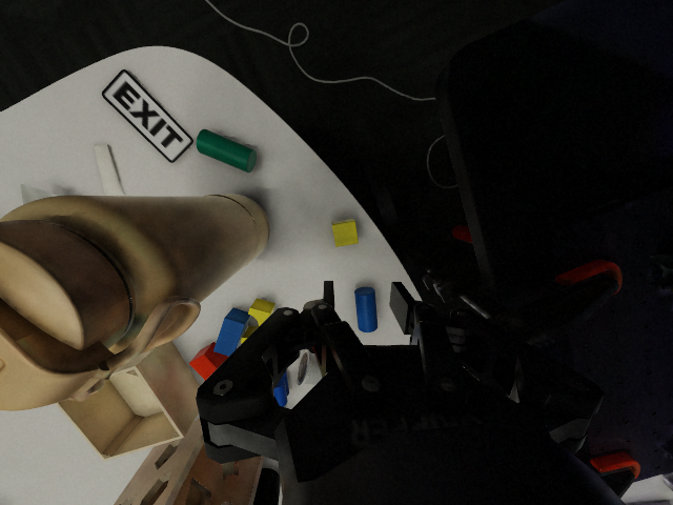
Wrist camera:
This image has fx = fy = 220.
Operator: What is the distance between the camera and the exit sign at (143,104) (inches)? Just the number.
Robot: 10
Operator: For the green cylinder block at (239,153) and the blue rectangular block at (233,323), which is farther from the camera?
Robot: blue rectangular block
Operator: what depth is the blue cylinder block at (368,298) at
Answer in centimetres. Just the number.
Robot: 31
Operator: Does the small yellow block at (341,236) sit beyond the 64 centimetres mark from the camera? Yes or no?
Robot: No
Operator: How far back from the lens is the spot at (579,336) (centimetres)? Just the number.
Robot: 19
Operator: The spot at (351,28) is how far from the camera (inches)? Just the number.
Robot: 32
